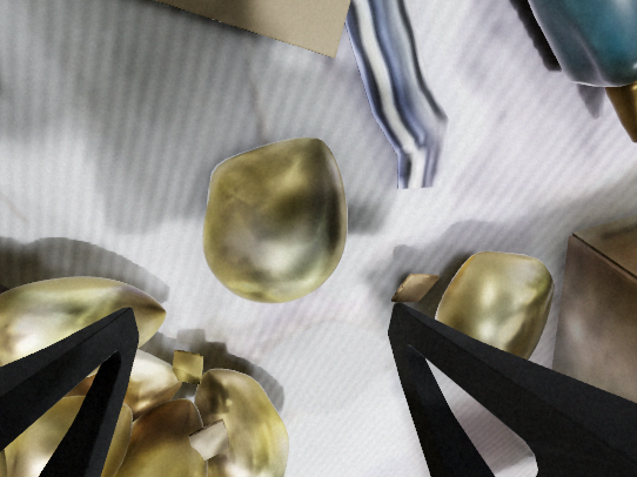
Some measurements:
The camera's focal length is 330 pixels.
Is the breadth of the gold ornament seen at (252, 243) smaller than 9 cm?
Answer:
Yep.
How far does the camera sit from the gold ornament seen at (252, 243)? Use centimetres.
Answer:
14.6
